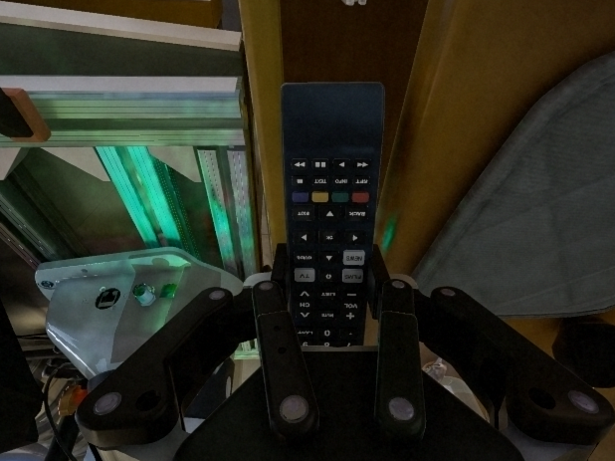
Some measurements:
<question>How much distance lies between the spot at <332, 397> and the black remote control at <320, 208>, point to point?</question>
<answer>3.1 inches.</answer>
<question>Between the spot at <18, 265> and the spot at <298, 418>, what's the distance?</question>
<answer>18.8 inches.</answer>
<question>Tell me if the spot at <96, 210> is farther away than the black remote control at <320, 208>. Reply YES or NO.</question>
<answer>YES.</answer>
<question>Which one is more distant from the lens: the spot at <129, 392> or the spot at <262, 55>?</question>
<answer>The spot at <262, 55>.</answer>
<question>How far off is the spot at <18, 265> from whoever took this picture?</question>
<answer>15.2 inches.</answer>
<question>What distance separates the spot at <298, 418> from the camera?</question>
<answer>2.8 inches.</answer>
<question>The spot at <262, 55> and the spot at <129, 392>: distance?</question>
<answer>6.0 inches.</answer>
